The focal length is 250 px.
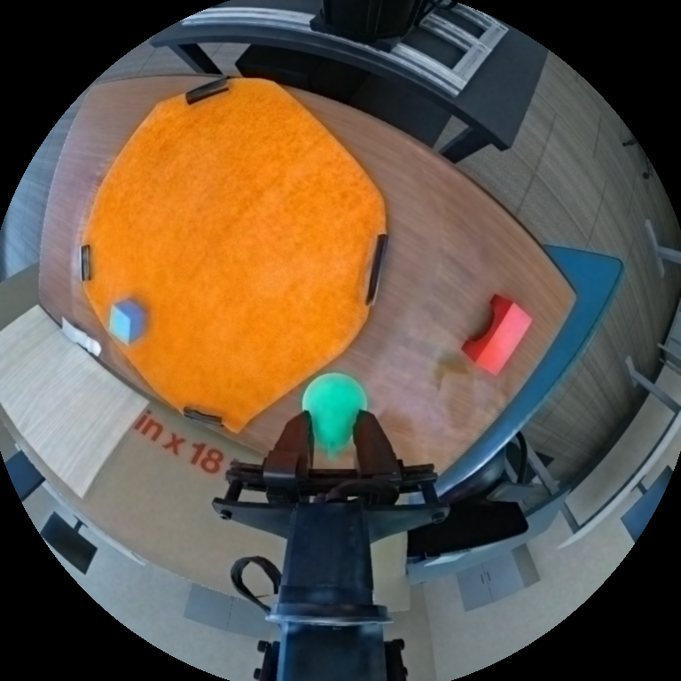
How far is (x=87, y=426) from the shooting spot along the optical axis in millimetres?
152

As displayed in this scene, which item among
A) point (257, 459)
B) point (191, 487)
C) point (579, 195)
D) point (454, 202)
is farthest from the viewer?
point (579, 195)

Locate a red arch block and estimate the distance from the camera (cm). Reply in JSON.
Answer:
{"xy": [512, 329], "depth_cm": 16.3}

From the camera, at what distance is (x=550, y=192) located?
2.206 feet

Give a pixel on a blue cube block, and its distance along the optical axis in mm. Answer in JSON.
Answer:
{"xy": [130, 313], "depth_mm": 166}

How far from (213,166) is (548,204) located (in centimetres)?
125.3

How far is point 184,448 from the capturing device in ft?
0.698

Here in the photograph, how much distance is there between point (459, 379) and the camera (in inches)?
8.40

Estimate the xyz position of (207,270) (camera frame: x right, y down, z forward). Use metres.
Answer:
(-0.106, -0.056, 0.173)

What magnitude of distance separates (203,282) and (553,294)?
324 mm

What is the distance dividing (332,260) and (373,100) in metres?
0.744

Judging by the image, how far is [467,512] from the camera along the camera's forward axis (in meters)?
0.670

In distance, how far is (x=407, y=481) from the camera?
0.309 feet

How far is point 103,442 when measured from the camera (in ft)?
0.508

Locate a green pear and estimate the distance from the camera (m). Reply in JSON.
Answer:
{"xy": [331, 429], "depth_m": 0.123}

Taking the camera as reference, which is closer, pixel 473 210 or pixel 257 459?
pixel 473 210

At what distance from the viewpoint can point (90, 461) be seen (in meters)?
0.131

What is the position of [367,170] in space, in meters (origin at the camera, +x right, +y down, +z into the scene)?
(0.019, -0.121, 0.147)

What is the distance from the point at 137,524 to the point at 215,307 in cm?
21.9

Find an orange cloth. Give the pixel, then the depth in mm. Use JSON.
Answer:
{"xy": [245, 227], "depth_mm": 161}

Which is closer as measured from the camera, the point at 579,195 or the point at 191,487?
the point at 191,487
